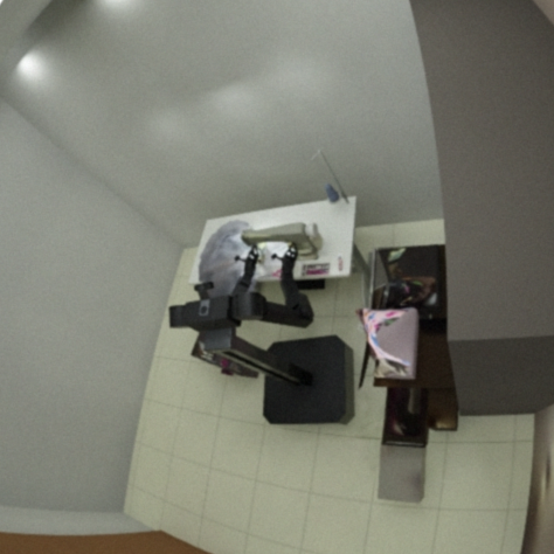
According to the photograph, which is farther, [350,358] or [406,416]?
[350,358]

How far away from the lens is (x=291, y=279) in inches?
78.78

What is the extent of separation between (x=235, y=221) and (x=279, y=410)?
138.6cm

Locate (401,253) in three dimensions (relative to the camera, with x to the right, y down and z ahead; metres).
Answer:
(0.702, -0.134, 1.963)

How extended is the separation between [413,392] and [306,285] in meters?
1.27

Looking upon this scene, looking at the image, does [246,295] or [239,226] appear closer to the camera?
[246,295]

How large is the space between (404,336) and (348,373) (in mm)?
766

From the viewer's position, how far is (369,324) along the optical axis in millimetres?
1777

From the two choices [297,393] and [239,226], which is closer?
[297,393]

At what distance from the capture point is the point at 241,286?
6.893 ft

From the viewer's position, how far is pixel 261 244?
240.8 centimetres

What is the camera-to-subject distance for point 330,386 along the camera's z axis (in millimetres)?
2290

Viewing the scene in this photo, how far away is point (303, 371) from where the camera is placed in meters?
2.27

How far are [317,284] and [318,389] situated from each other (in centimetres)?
88.4

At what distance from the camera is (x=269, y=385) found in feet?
8.22

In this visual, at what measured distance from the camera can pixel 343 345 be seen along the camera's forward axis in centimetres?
237.4

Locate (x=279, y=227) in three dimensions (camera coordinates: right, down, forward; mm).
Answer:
(16, -287, 2088)
